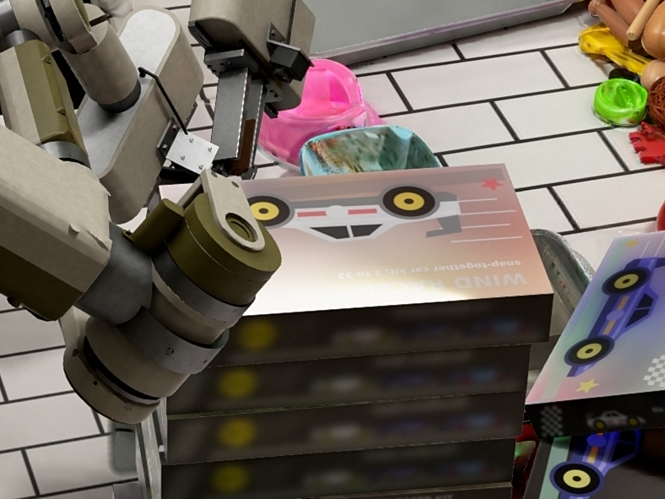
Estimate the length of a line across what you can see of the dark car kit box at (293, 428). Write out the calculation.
Real size ≈ 25.1 cm
Opposite edges: (160, 431), (523, 423)
Size in the image = √((523 - 160)² + (431 - 423)²) = 363 px
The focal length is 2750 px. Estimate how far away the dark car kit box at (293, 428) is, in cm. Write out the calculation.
Distance = focal length · real size / size in the image = 2750 · 25.1 / 363 = 190.2 cm
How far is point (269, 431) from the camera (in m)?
1.857
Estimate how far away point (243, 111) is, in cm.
222.8
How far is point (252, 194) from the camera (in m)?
1.908
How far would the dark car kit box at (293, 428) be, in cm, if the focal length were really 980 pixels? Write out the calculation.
Distance = focal length · real size / size in the image = 980 · 25.1 / 363 = 67.8 cm
